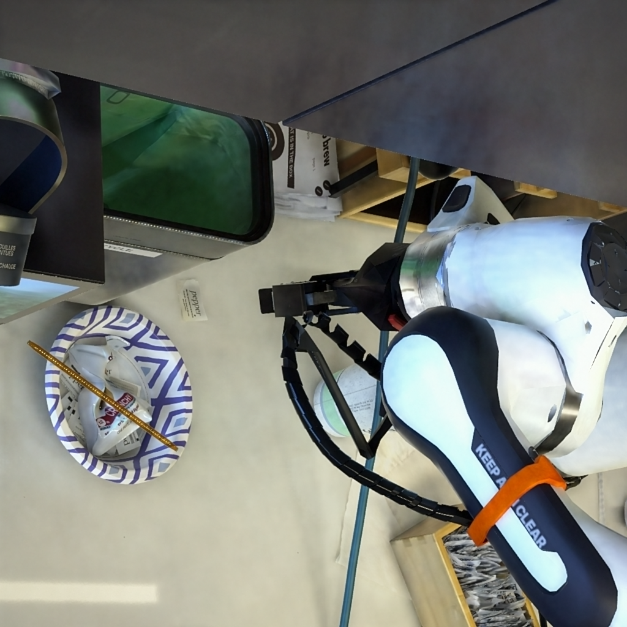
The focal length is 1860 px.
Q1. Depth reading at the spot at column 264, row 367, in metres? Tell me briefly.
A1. About 1.73 m.

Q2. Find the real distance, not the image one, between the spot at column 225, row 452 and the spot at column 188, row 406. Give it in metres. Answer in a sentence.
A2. It's about 0.08 m.

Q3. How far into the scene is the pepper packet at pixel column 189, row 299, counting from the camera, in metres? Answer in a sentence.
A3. I'd estimate 1.69 m.

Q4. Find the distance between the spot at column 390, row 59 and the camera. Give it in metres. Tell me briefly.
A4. 0.89 m.

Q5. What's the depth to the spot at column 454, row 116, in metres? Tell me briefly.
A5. Maybe 0.97 m.

